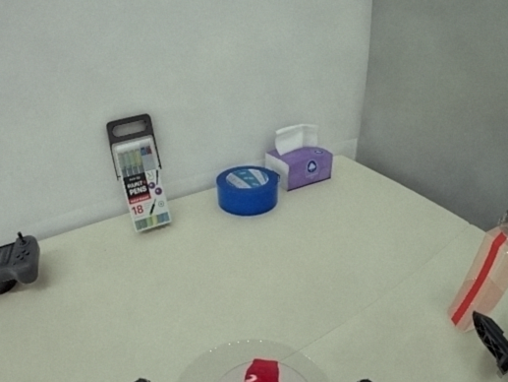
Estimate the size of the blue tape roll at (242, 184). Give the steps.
Actual size ≈ 11.1 cm
Opposite edges: (217, 191), (277, 191)
Size in pixels = 277 − 217 = 60 px
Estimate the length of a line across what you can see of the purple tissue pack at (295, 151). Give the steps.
Actual size ≈ 13.1 cm
Opposite edges: (288, 127), (306, 185)
Size in pixels = √((306 − 288)² + (185 − 127)²) = 61 px
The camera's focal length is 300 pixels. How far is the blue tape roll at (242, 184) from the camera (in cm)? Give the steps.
Distance from the camera = focal length × actual size ÷ size in pixels = 300 × 11.1 ÷ 60 = 55.5 cm
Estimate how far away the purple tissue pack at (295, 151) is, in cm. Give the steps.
Distance from the camera = focal length × actual size ÷ size in pixels = 300 × 13.1 ÷ 61 = 64.4 cm
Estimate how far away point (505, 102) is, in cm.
43.7
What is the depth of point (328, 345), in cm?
31.2
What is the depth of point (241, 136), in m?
0.618
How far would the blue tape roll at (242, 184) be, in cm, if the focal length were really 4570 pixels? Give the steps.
Distance from the camera = focal length × actual size ÷ size in pixels = 4570 × 11.1 ÷ 60 = 845.5 cm
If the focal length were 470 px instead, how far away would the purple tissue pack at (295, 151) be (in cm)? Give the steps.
Distance from the camera = focal length × actual size ÷ size in pixels = 470 × 13.1 ÷ 61 = 100.9 cm
